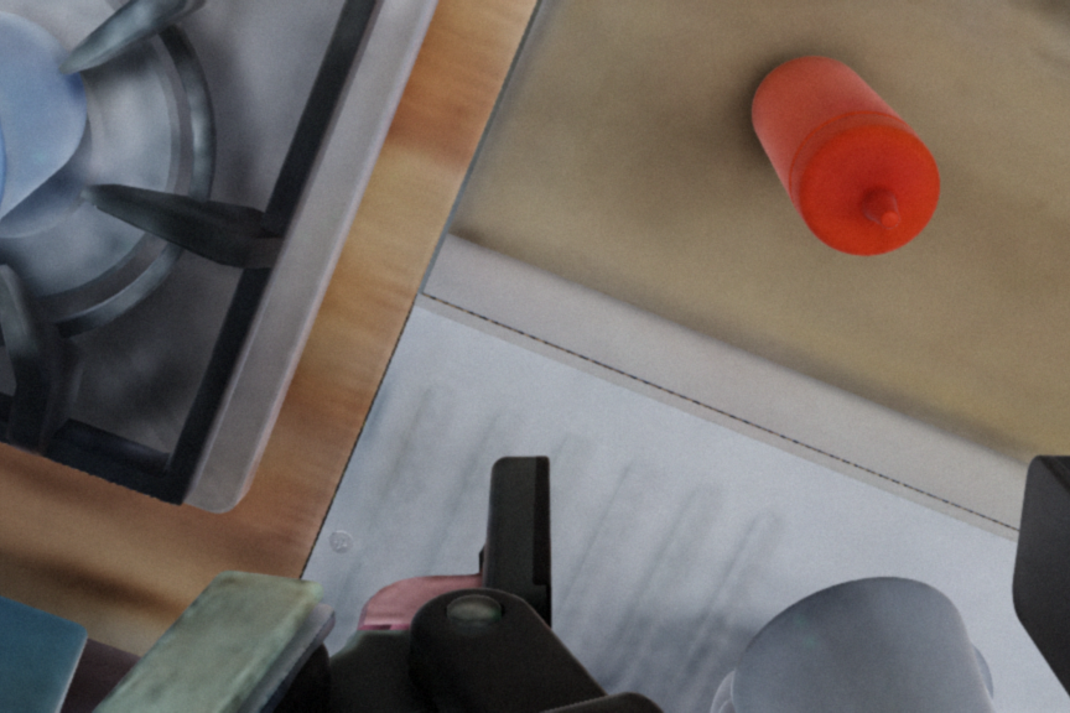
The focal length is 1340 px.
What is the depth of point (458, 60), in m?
0.311
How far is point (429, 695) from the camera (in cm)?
11.8
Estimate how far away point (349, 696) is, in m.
0.118
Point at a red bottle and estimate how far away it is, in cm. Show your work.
Position in the image: (830, 109)
Opposite edges: (787, 193), (899, 115)
Apparent span = sqrt((899 - 787)^2 + (193 - 115)^2) = 136 px
Real span ≈ 3.2 cm
Distance = focal length * real span / apparent span = 1340 * 3.2 / 136 = 31.5 cm
